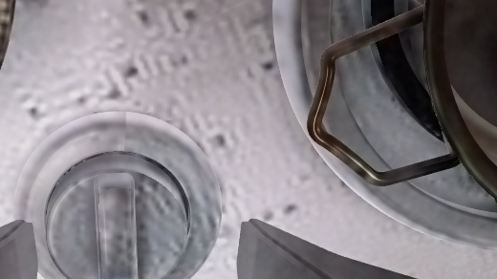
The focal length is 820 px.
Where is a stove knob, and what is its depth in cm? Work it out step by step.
Position in the image: (132, 223)
Edges: (46, 226), (187, 226)
Size in pixels = 187 - 46 = 141 px
Physical size ≈ 3.6 cm
Distance from the camera = focal length × physical size / size in pixels = 820 × 3.6 / 141 = 20.9 cm
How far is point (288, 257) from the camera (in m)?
0.097
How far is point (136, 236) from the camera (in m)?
0.207
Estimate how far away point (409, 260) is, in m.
0.227
